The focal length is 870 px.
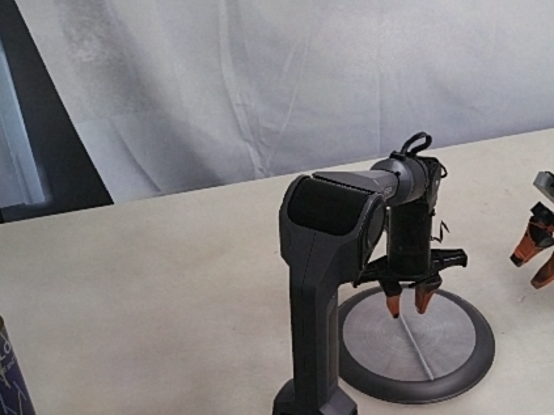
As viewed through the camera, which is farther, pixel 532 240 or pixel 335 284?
pixel 532 240

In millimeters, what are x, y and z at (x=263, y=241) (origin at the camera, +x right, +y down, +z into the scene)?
(-23, 61, 1549)

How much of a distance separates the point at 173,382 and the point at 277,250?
339 mm

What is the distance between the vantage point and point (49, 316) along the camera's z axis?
1423 mm

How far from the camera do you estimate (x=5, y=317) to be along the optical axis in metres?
1.426

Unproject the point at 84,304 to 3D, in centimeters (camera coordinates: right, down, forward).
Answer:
(-32.0, 16.1, 144.1)

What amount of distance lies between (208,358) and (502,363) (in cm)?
44.0

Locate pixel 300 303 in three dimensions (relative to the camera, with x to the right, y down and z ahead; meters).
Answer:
(0.024, 0.098, 0.885)

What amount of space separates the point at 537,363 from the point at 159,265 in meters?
0.649

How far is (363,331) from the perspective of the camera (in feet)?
4.345

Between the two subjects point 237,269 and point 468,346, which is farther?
point 237,269

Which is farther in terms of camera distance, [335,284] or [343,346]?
[343,346]

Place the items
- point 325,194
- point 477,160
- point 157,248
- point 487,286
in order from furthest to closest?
point 477,160, point 157,248, point 487,286, point 325,194

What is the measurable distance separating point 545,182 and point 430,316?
26.6 cm

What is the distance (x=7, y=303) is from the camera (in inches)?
57.29

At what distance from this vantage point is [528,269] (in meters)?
1.446

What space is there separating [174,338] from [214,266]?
0.181 meters

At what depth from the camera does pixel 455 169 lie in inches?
66.77

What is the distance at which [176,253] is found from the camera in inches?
60.49

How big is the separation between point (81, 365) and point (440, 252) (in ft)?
1.867

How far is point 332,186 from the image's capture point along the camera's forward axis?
2.909 feet

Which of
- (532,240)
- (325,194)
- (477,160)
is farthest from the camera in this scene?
(477,160)

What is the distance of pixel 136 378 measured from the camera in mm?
1297
